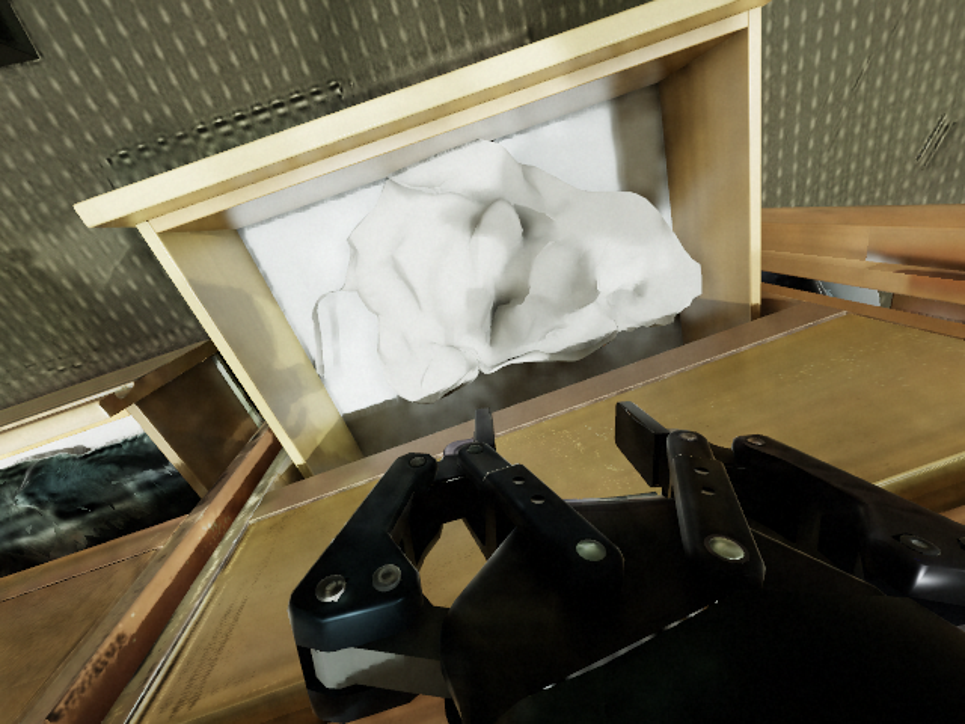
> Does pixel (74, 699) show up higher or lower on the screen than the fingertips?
Lower.
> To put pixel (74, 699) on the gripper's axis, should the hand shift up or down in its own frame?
Down.
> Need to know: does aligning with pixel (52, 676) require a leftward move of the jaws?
Yes.
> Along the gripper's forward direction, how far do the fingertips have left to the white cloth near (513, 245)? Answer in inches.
About 11.7in.
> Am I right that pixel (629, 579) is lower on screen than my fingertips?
Yes.
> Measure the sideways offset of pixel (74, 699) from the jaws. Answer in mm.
303mm left.
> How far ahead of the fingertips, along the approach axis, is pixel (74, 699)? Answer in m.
About 0.019m.
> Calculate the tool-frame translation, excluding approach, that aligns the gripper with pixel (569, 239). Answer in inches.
3.0in right, 4.1in up.
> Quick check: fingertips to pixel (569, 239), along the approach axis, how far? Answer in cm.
About 29.7cm.
